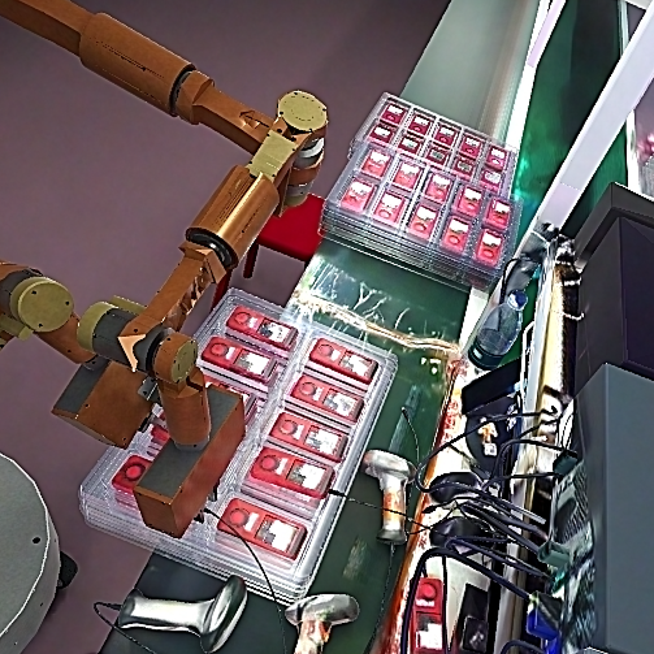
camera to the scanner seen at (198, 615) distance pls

73.2 cm.

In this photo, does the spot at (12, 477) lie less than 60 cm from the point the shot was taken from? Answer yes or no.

No.

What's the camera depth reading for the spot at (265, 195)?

65.1 cm.

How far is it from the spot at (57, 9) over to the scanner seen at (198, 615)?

74.1 cm.

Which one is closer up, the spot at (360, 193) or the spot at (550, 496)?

The spot at (550, 496).

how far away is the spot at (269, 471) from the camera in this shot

83.1 cm.

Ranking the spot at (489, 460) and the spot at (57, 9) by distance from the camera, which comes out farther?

The spot at (489, 460).

